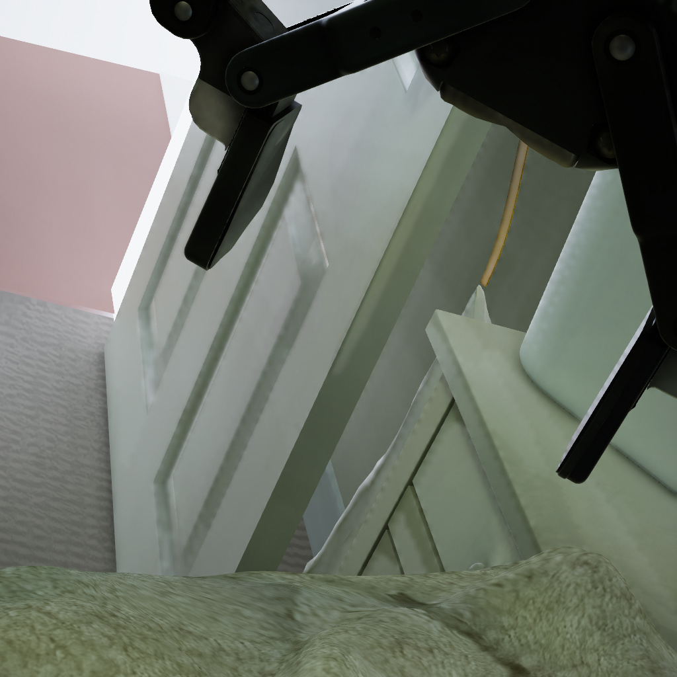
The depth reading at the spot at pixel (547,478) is 1070 mm.
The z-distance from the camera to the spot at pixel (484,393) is 1131 mm.
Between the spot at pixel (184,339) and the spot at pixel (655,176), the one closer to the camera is the spot at pixel (655,176).
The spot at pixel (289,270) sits 1579 mm from the camera.
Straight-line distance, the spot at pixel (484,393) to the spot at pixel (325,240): 398 mm.
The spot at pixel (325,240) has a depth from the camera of 1494 mm.
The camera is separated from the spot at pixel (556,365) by 1152 mm.
